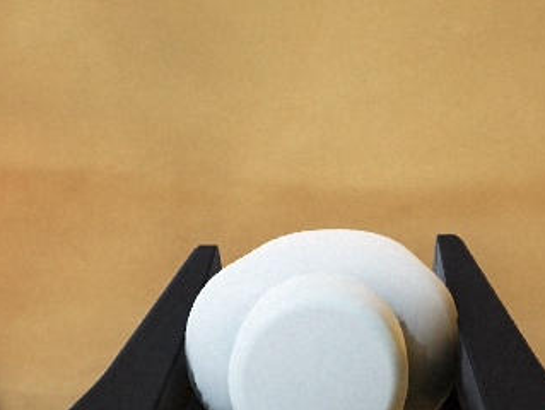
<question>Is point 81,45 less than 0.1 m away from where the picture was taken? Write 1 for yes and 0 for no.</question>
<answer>0</answer>
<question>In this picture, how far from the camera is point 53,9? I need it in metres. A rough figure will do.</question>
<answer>around 0.18 m</answer>
